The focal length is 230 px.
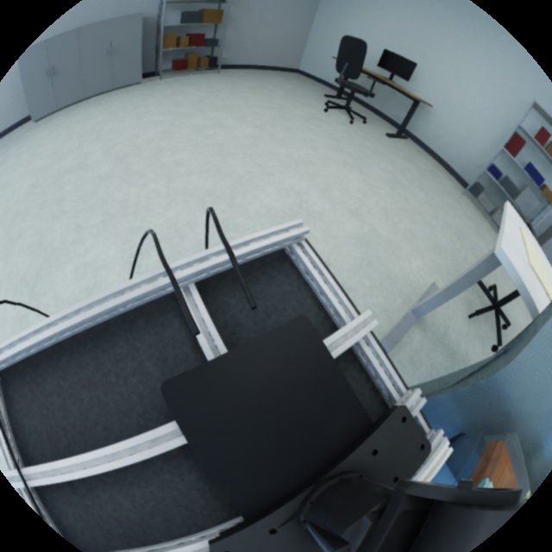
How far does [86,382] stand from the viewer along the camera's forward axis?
0.161 m

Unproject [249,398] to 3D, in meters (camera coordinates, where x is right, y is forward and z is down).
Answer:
(-0.019, 0.151, 0.089)

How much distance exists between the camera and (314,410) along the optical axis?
157mm

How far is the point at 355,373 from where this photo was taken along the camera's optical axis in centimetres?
22.9

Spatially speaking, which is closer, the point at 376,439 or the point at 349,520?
the point at 349,520

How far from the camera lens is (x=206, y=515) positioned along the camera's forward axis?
12.5 cm

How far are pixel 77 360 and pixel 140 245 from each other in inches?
5.83

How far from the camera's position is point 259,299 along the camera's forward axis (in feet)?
0.820

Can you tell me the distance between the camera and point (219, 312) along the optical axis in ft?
0.764

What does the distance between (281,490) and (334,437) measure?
59 millimetres

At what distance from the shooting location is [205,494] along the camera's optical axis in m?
0.138

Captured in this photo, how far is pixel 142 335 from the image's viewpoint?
0.202m

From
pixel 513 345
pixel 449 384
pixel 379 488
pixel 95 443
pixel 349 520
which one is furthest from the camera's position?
pixel 449 384

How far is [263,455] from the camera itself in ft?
0.433

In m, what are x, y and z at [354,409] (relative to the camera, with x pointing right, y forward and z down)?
(0.065, 0.163, 0.110)

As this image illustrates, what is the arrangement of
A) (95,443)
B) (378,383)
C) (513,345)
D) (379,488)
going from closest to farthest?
1. (379,488)
2. (95,443)
3. (378,383)
4. (513,345)

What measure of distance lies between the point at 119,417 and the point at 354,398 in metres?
0.216

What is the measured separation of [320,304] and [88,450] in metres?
0.303

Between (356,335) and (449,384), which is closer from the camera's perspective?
(356,335)

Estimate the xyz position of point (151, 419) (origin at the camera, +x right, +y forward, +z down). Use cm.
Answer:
(-11.5, 16.4, 13.2)

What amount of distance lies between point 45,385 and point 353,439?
0.311 meters

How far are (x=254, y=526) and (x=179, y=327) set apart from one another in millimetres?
191

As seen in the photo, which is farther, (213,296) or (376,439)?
(213,296)
